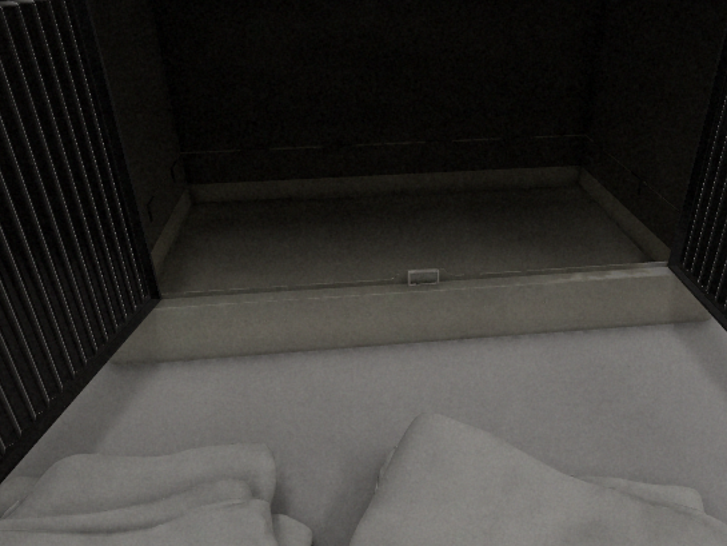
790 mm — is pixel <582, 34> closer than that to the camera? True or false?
True.

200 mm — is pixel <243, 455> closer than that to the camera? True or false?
False.

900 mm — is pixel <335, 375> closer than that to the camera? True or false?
True.

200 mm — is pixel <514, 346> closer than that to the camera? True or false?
False.

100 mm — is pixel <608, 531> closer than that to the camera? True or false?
False.

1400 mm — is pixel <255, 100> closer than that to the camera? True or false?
True.

